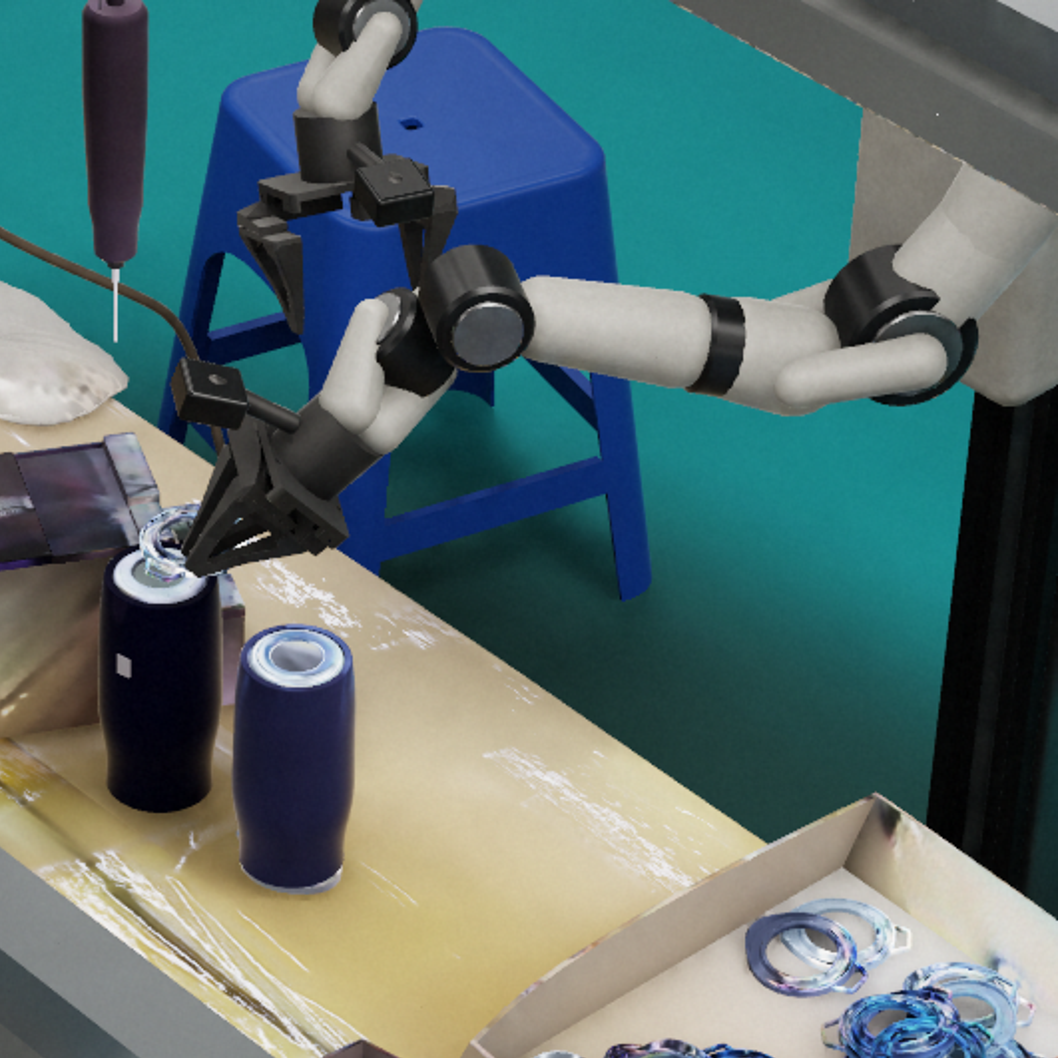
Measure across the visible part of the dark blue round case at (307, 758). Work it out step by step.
True span ≈ 7.8 cm
Opposite edges: (233, 757), (354, 760)
Span in pixels = √((354 − 233)² + (760 − 757)²) = 121 px
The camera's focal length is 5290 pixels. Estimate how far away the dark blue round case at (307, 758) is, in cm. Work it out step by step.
Depth = focal length × true span / span in pixels = 5290 × 7.8 / 121 = 341.0 cm
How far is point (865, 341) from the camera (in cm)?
336.4
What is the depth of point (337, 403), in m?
3.33
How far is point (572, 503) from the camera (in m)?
4.87
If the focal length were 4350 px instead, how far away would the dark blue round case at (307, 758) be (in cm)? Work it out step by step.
Depth = focal length × true span / span in pixels = 4350 × 7.8 / 121 = 280.4 cm
